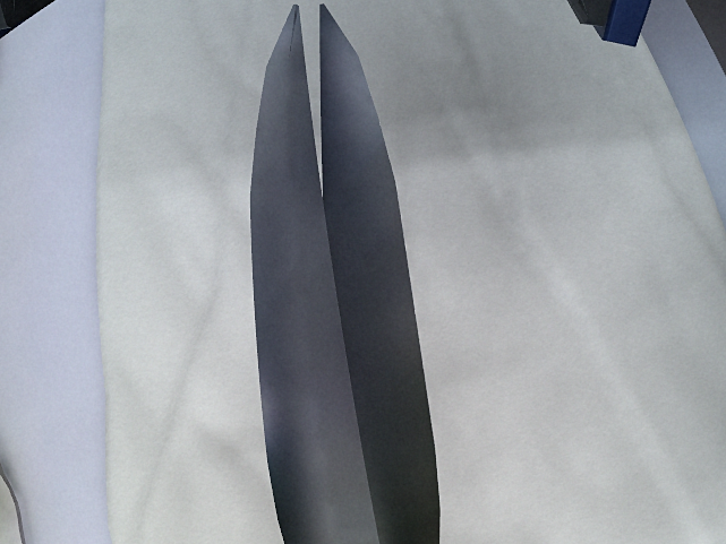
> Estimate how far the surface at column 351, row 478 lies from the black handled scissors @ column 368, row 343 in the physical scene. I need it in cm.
2.8 cm
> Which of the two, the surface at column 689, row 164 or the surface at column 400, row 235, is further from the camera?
the surface at column 689, row 164
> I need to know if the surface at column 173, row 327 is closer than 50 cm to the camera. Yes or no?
yes
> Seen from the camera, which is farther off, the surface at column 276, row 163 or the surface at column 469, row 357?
the surface at column 469, row 357
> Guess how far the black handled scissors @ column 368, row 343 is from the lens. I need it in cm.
10.0 cm
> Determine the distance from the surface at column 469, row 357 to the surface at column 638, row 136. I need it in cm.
16.3 cm
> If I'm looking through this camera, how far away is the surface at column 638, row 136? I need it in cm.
27.3 cm
